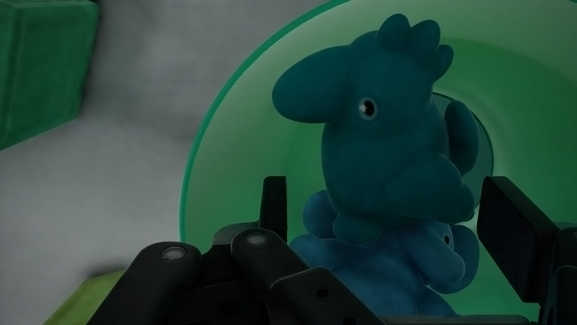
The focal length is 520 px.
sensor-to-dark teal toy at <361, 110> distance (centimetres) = 15.5
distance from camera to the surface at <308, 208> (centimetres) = 21.2
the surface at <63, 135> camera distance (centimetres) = 24.3
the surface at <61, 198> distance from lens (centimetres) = 25.5
